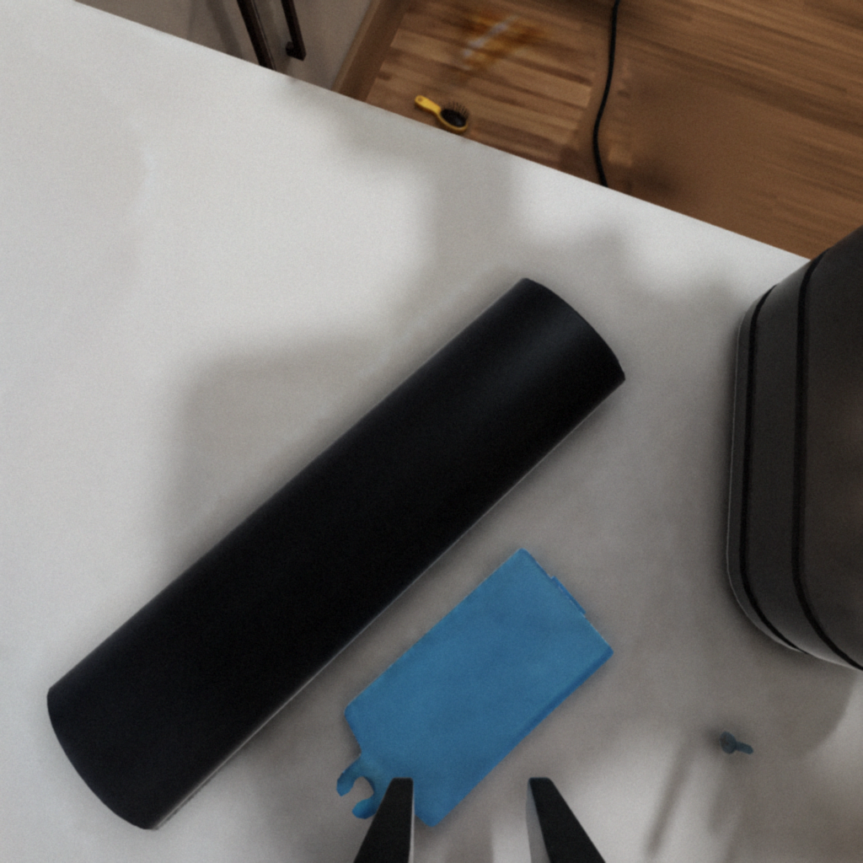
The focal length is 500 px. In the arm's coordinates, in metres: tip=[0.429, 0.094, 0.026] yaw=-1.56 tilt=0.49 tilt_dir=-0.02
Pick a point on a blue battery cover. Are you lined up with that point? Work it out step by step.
Blue battery cover: pixel (479, 689)
Spot straight below the gripper: (461, 745)
Gap right in the image ≈ 0.005 m
Gap up in the image ≈ 0.012 m
Image right, in the arm's axes = (cos(yaw), sin(yaw)) = (cos(-1.56), sin(-1.56)) = (0.011, -1.000)
Image up, in the arm's axes = (-sin(yaw), cos(yaw)) = (1.000, 0.011)
Move = gap right * image right + gap up * image up = 0.005 * (0.011, -1.000) + 0.012 * (1.000, 0.011) = (0.012, -0.005) m
New position = tip + move = (0.429, 0.094) + (0.012, -0.005) = (0.441, 0.089) m
Length of the move = sqrt(0.012^2 + (-0.005)^2) = 0.013 m
Lined up (within 0.02 m)? 0.013 < 0.02, so yes
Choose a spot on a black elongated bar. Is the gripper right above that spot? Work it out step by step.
Black elongated bar: pixel (212, 690)
Spot straight below the gripper: (461, 745)
Gap right in the image ≈ -0.054 m
Gap up in the image ≈ 0.016 m
Image right, in the arm's axes = (cos(yaw), sin(yaw)) = (cos(-1.56), sin(-1.56)) = (0.011, -1.000)
Image up, in the arm's axes = (-sin(yaw), cos(yaw)) = (1.000, 0.011)
Move = gap right * image right + gap up * image up = -0.054 * (0.011, -1.000) + 0.016 * (1.000, 0.011) = (0.015, 0.054) m
New position = tip + move = (0.429, 0.094) + (0.015, 0.054) = (0.444, 0.148) m
Length of the move = sqrt(0.015^2 + 0.054^2) = 0.056 m
Lined up (within 0.02 m)? 0.056 >= 0.02, so no
